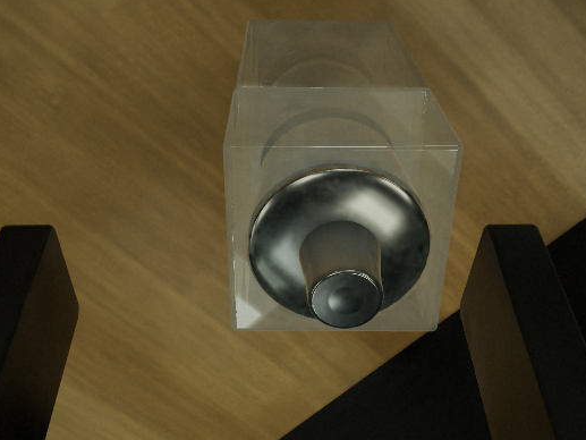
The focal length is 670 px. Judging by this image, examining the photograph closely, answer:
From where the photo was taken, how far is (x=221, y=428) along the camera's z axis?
0.797 feet

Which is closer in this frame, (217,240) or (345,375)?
(217,240)

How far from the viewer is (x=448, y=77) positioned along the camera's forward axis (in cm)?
17.8

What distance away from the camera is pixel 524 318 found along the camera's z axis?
0.087 m

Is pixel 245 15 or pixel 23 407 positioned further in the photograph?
pixel 245 15

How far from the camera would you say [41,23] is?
0.554ft

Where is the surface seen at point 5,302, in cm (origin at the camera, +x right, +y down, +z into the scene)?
(-3.8, 1.1, 8.7)

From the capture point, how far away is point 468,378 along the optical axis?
1203mm

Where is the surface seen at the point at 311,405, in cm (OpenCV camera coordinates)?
(0.6, 6.5, 23.8)

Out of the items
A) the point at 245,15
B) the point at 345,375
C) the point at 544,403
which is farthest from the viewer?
the point at 345,375

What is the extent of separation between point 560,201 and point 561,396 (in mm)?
130

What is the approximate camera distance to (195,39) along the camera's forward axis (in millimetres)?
172

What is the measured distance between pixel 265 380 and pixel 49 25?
0.133m

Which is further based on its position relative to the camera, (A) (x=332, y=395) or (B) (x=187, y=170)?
(A) (x=332, y=395)

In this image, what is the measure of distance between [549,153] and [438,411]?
1.131 m

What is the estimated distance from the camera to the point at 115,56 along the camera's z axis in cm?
17.4

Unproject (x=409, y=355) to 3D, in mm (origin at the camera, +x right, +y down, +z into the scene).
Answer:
(201, 234, 1175)

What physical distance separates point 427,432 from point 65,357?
4.125ft

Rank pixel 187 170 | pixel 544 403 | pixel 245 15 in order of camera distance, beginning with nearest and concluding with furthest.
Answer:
pixel 544 403 < pixel 245 15 < pixel 187 170

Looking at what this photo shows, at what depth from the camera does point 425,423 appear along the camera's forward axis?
125.8cm

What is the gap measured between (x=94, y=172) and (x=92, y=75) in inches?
1.15

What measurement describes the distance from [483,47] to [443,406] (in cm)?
115.1

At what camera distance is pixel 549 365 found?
82 mm
